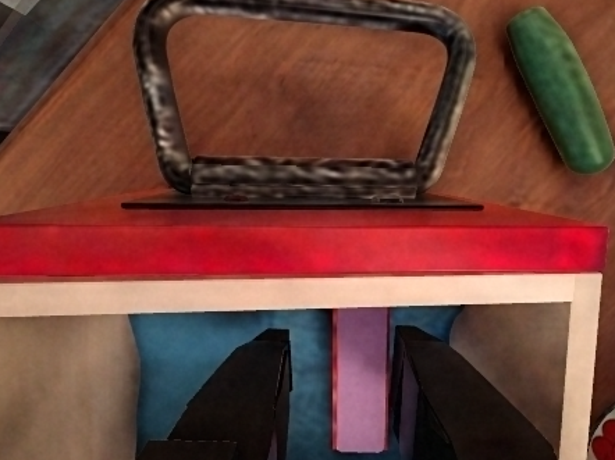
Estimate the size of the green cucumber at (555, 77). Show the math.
True size ≈ 7.1 cm
Edges: (524, 11), (600, 172)
Apparent size = √((600 - 524)² + (172 - 11)²) = 178 px
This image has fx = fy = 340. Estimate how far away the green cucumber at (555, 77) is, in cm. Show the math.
Depth = focal length × true size / apparent size = 340 × 7.1 / 178 = 13.6 cm
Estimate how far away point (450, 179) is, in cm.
14.8
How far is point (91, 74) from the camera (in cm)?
12.9
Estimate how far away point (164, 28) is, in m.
0.098
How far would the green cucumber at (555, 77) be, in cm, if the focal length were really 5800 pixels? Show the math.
Depth = focal length × true size / apparent size = 5800 × 7.1 / 178 = 231.3 cm
